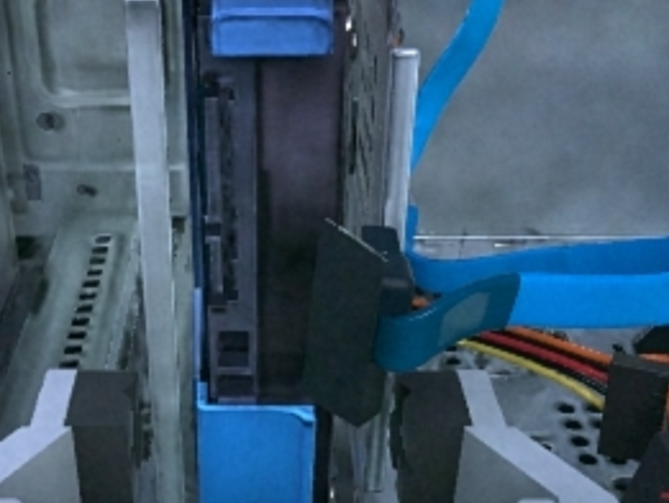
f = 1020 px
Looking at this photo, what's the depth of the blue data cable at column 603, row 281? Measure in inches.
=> Its depth is about 5.6 inches.
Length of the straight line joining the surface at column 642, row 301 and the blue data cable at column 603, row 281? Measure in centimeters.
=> That's roughly 0.9 centimeters.
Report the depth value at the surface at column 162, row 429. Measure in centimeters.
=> Roughly 17.5 centimeters.
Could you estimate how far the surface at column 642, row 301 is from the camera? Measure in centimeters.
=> Somewhere near 14.6 centimeters.
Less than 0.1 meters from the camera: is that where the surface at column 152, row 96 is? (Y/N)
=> N
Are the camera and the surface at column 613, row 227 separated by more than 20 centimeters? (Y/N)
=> Y
